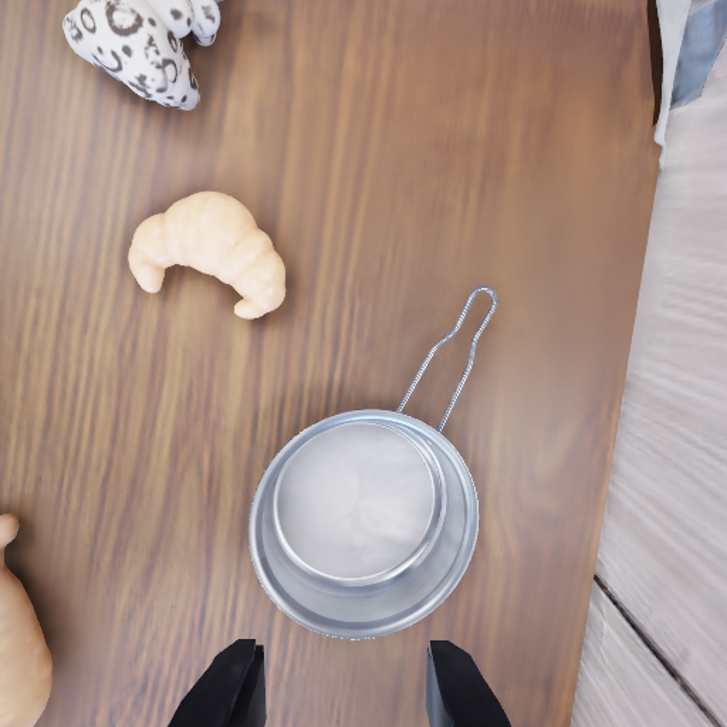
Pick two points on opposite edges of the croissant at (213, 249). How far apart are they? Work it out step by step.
Physical size ≈ 6.2 cm
Opposite edges: (136, 229), (285, 269)
Size in pixels = √((285 − 136)² + (269 − 229)²) = 154 px
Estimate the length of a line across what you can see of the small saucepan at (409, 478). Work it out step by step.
Physical size ≈ 8.4 cm
Opposite edges: (354, 410), (472, 555)
Size in pixels = √((472 − 354)² + (555 − 410)²) = 187 px
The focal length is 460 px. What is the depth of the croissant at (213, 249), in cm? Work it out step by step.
Depth = focal length × physical size ÷ size in pixels = 460 × 6.2 ÷ 154 = 18.5 cm
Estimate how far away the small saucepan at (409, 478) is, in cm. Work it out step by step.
Depth = focal length × physical size ÷ size in pixels = 460 × 8.4 ÷ 187 = 20.7 cm
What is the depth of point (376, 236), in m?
0.220
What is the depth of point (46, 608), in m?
0.204
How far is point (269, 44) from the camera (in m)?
0.208
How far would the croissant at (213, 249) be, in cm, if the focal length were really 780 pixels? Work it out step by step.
Depth = focal length × physical size ÷ size in pixels = 780 × 6.2 ÷ 154 = 31.4 cm
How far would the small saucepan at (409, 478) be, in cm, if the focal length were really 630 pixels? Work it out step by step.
Depth = focal length × physical size ÷ size in pixels = 630 × 8.4 ÷ 187 = 28.3 cm
